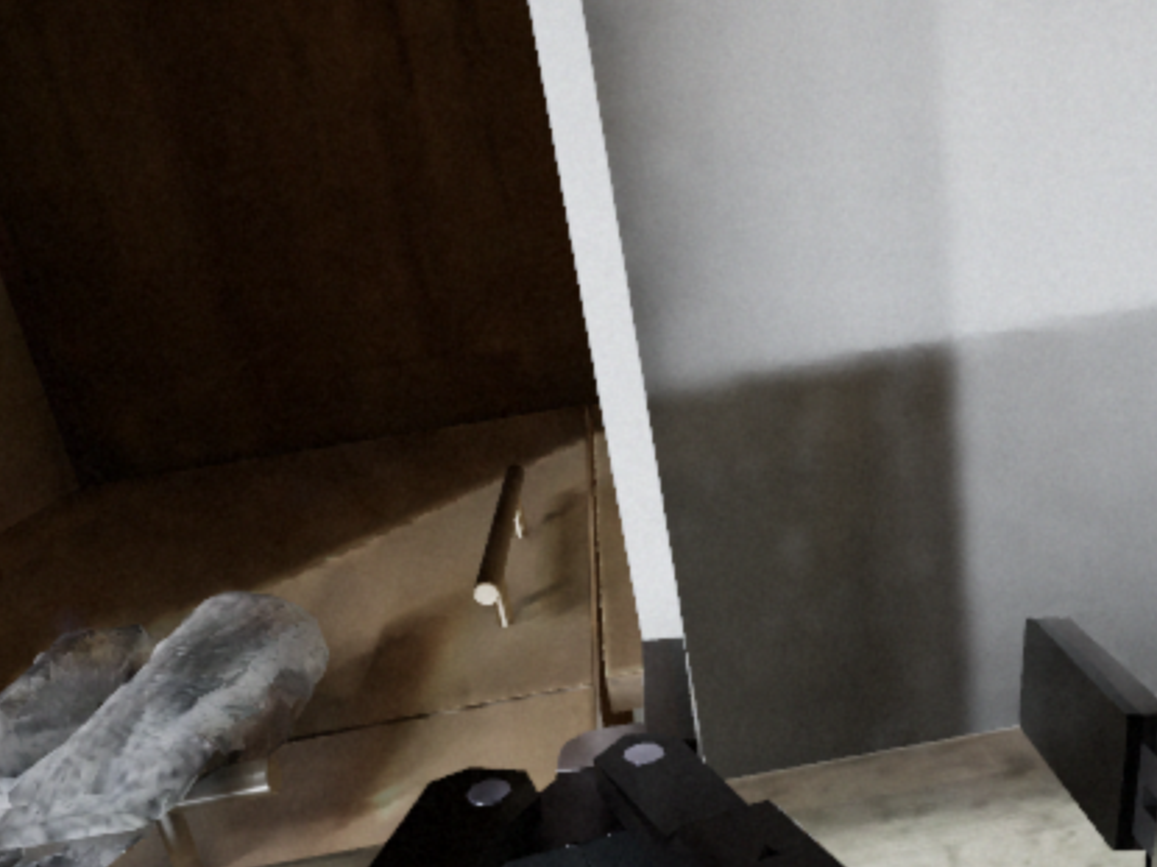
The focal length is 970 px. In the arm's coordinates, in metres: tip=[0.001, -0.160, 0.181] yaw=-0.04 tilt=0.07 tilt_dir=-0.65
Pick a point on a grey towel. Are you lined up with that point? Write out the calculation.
Grey towel: pixel (57, 793)
Spot straight below the gripper: (716, 436)
Error right in the image ~ -0.214 m
Error up in the image ~ -0.087 m
Image right, in the arm's axes = (cos(yaw), sin(yaw)) = (cos(-0.04), sin(-0.04)) = (0.999, -0.040)
Image up, in the arm's axes = (-sin(yaw), cos(yaw)) = (0.040, 0.999)
Move = error right * image right + error up * image up = -0.214 * (0.999, -0.040) + (-0.087) * (0.040, 0.999) = (-0.217, -0.078) m
Target = tip + move = (0.001, -0.160) + (-0.217, -0.078) = (-0.216, -0.238) m
Distance to move = sqrt((-0.217)**2 + (-0.078)**2) = 0.231 m
Lined up (within 0.02 m)? 0.231 >= 0.02, so no
